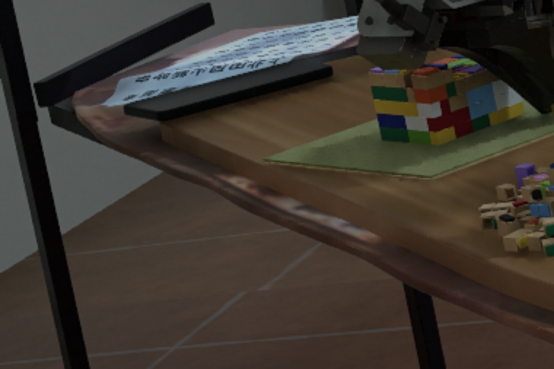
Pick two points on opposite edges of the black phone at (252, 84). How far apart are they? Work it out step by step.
True span ≈ 16.8 cm
Endpoints: (130, 116), (329, 64)
Span in pixels = √((329 - 130)² + (116 - 64)²) = 206 px
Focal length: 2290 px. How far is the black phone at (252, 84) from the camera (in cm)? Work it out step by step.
Distance = focal length · true span / span in pixels = 2290 · 16.8 / 206 = 186.8 cm
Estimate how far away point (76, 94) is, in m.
2.167
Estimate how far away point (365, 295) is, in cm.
301.8
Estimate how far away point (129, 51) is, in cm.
225.5
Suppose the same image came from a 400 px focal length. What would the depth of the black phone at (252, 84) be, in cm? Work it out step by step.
Distance = focal length · true span / span in pixels = 400 · 16.8 / 206 = 32.6 cm
